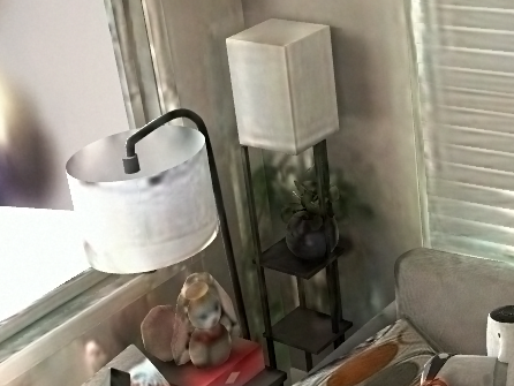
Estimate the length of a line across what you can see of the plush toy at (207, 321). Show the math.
Physical span ≈ 24.5 cm
Edge pixels: (205, 283), (211, 368)
Span in pixels = √((211 − 205)² + (368 − 283)²) = 85 px
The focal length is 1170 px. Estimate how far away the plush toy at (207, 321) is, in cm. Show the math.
Depth = focal length × physical span / span in pixels = 1170 × 24.5 / 85 = 337.2 cm
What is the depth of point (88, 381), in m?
2.873
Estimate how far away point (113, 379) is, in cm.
169.7
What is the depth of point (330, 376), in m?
3.052
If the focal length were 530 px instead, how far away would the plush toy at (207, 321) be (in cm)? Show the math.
Depth = focal length × physical span / span in pixels = 530 × 24.5 / 85 = 152.8 cm
